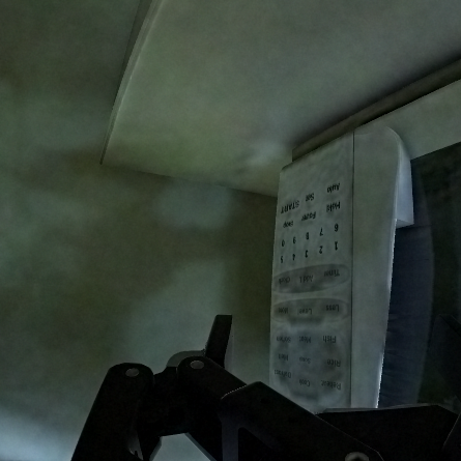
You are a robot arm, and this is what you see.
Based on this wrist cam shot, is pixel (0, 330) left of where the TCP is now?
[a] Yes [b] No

a

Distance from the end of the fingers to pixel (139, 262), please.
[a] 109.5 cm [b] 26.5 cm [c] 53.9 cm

b

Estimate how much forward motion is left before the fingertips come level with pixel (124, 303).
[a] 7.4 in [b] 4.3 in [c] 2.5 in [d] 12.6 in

a

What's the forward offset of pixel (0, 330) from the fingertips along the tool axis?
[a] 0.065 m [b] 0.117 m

b

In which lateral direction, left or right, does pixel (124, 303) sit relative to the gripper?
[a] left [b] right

a

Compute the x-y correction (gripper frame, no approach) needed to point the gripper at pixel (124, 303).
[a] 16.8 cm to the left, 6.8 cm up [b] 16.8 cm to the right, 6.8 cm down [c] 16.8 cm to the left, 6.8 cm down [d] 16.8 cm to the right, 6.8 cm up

c

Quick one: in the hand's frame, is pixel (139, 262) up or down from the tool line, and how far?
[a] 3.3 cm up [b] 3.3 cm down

b

